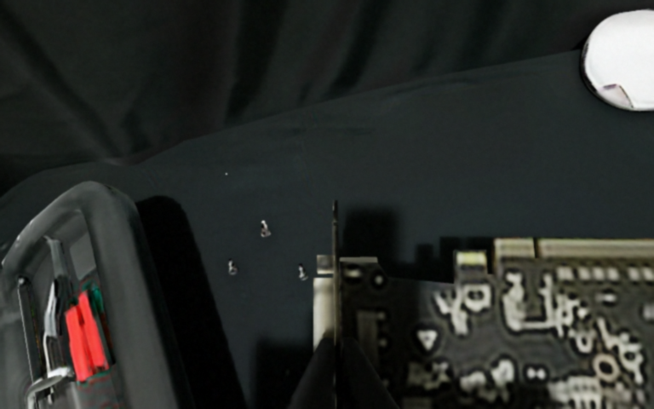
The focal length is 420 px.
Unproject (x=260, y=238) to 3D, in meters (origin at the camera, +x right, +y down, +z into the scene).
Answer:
(-0.036, 0.018, 0.229)

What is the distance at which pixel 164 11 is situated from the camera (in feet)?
0.556

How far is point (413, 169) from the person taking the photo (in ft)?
0.773

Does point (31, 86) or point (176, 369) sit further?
point (31, 86)

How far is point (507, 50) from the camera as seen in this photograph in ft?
0.899

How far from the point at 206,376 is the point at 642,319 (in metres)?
0.181

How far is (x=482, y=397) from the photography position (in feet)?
0.353

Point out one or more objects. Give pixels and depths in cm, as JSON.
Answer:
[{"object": "silver hex key", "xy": [32, 388], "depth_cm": 19.3}]

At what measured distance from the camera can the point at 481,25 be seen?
0.799 ft

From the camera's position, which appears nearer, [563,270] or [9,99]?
[563,270]

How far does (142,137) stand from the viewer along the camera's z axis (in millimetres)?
233

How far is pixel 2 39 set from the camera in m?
0.159

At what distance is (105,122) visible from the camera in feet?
0.692

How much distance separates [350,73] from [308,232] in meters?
0.098

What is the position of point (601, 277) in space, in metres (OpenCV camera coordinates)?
(0.077, 0.020, 0.118)

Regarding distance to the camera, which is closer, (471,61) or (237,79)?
(237,79)

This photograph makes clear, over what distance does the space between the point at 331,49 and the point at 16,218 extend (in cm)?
20.7

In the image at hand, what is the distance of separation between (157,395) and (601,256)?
0.150 metres
